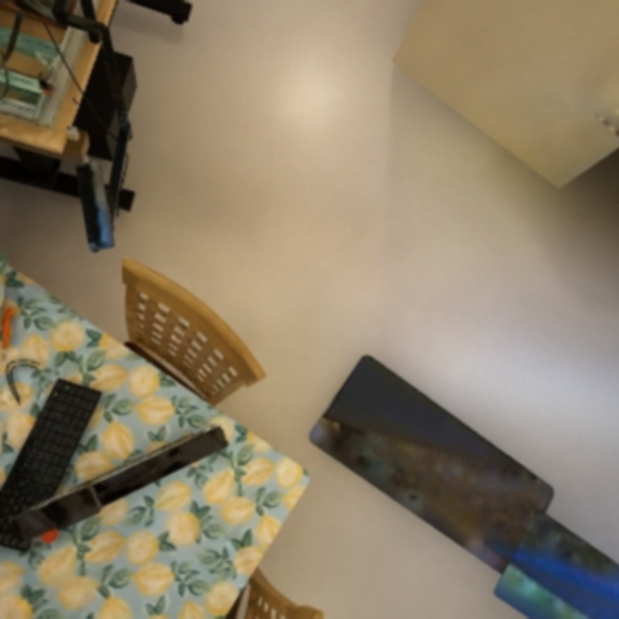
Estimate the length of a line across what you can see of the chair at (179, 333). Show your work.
Real size ≈ 40.3 cm
Opposite edges: (125, 296), (252, 384)
Size in pixels = √((252 − 125)² + (384 − 296)²) = 155 px
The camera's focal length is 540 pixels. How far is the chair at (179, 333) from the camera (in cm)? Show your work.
Depth = focal length × real size ÷ size in pixels = 540 × 40.3 ÷ 155 = 140.4 cm
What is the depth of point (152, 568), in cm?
129.6
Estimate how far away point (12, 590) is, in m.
1.208
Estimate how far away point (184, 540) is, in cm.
132.9
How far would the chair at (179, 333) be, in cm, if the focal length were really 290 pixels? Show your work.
Depth = focal length × real size ÷ size in pixels = 290 × 40.3 ÷ 155 = 75.4 cm
